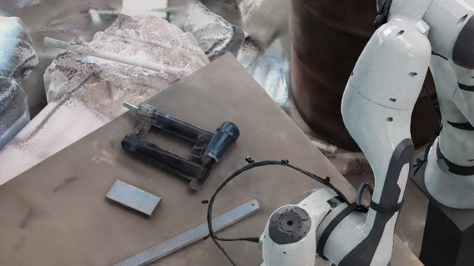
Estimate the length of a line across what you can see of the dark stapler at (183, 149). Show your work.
Real size ≈ 21.5 cm
Endpoints: (124, 137), (221, 157)
Apparent size = √((221 − 124)² + (157 − 137)²) = 99 px
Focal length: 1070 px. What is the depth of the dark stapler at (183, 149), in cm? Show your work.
Distance = focal length × real size ÷ apparent size = 1070 × 21.5 ÷ 99 = 232.4 cm
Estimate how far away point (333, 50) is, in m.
3.005
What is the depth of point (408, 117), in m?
1.653
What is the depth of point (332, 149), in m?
3.357
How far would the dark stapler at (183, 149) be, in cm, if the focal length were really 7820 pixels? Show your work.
Distance = focal length × real size ÷ apparent size = 7820 × 21.5 ÷ 99 = 1698.3 cm
